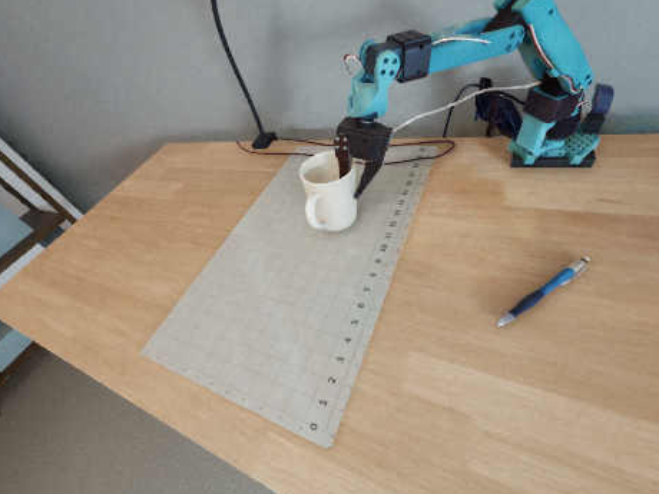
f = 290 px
- From this vantage point, how far off is the blue pen at (513, 312)? Report lengths in cm. Number only.
= 32.6
- Which one's nearer, the surface at (238, 431) or the mug at (323, 191)?
= surface at (238, 431)
- Depth order question: does the surface at (469, 209) come after the grey cutting mat at (252, 341) going away from the camera? Return a boolean.
= true
- Tell me the distance from the viewpoint to the surface at (519, 486). Report lengths in cm. Number only.
= 23.5
- Find how much deeper the surface at (112, 69) is than the surface at (383, 269) in this image. Report lengths in cm. Number only.
= 50.5
